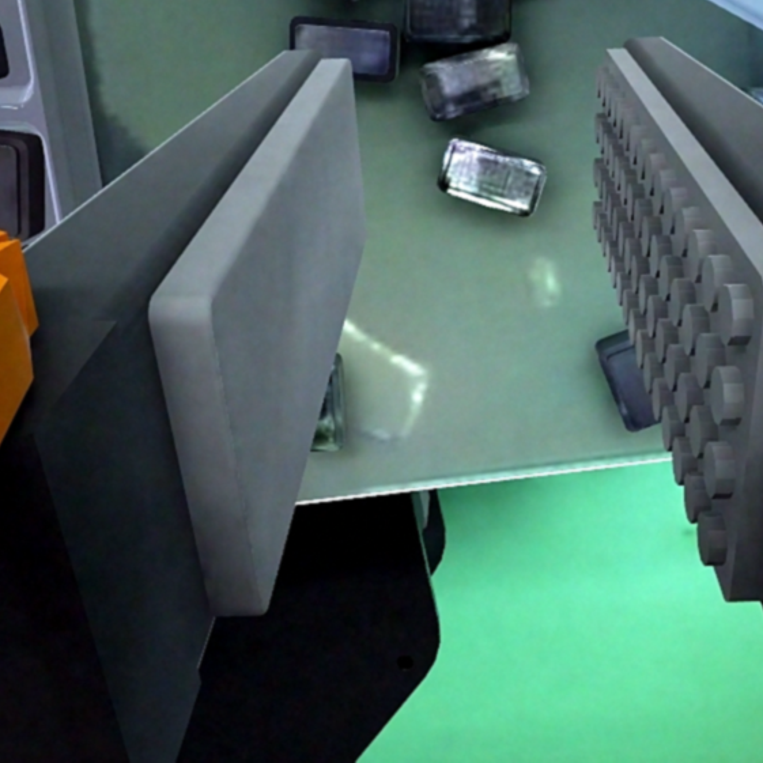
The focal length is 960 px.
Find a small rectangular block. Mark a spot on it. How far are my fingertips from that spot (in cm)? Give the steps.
Where the fingertips would meet: at (476, 151), depth ≈ 10.4 cm
Small rectangular block: at (510, 192), depth ≈ 25.5 cm
Ahead = object depth - fingertip depth = 25.5 - 10.4 = 15.1 cm
Right of the fingertips ≈ 1.0 cm
Down from the fingertips ≈ -2.4 cm
Straight-line distance = √(ahead² + right² + down²) = √(15.1² + 1.0² + (-2.4)²) = 15.3 cm
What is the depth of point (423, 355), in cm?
28.4
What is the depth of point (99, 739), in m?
0.041
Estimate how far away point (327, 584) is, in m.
0.678
